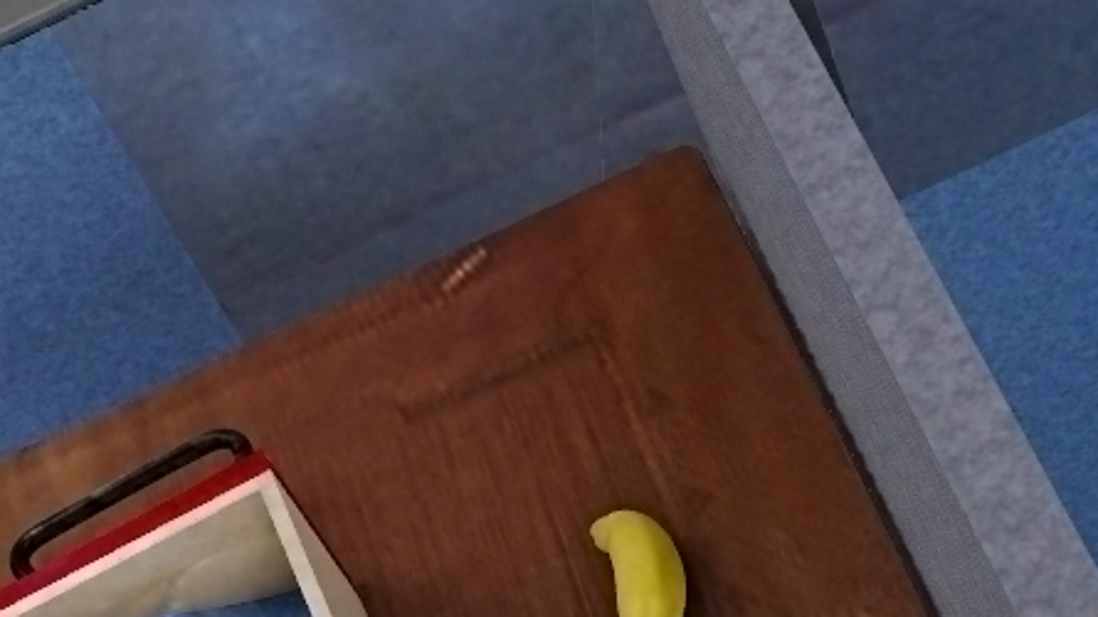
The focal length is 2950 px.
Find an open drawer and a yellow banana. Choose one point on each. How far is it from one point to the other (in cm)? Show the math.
Open drawer: at (270, 544), depth: about 102.7 cm
Yellow banana: at (642, 561), depth: about 101.3 cm
Offset across the image: about 12.9 cm
Depth offset = 102.7 - 101.3 = 1.4 cm
Straight-line distance = sqrt(offset across the image^2 + depth offset^2) = sqrt(12.9^2 + 1.4^2) = 13.0 cm
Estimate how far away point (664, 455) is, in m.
1.063
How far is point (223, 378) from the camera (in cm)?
115.5
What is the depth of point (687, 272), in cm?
110.5
